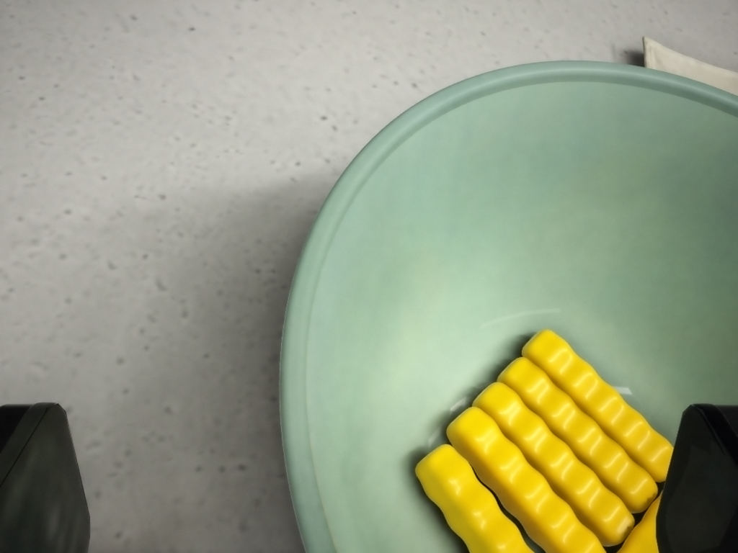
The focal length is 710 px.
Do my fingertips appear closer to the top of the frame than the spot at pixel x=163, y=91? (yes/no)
No.
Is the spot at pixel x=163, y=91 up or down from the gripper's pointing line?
Down.
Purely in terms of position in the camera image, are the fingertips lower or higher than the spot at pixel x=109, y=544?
Higher.
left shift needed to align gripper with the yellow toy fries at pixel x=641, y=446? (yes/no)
No.
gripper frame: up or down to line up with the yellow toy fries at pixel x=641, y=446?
Down.
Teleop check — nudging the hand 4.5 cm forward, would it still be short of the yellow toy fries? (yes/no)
Yes.
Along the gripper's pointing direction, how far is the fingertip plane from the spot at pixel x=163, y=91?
18.2 cm.
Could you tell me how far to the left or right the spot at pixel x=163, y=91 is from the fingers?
Left: 7.2 cm.
